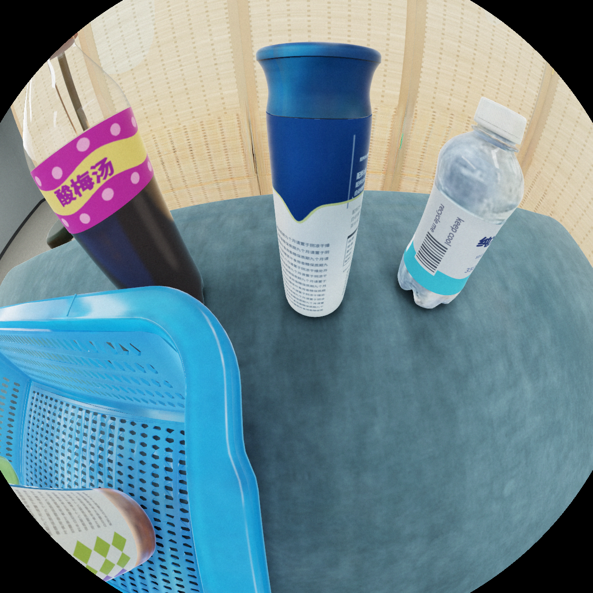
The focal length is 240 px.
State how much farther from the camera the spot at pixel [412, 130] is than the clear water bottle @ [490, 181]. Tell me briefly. 50.4 centimeters farther.
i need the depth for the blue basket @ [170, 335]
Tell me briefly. Depth: 6.7 centimeters.
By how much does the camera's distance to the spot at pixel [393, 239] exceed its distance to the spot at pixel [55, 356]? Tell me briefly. Around 13.7 centimeters deeper.
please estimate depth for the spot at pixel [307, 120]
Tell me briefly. 6.8 centimeters.
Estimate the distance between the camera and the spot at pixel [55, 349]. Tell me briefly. Around 8.8 centimeters.
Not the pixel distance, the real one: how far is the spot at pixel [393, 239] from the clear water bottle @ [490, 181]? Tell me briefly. Estimated: 15.2 centimeters.
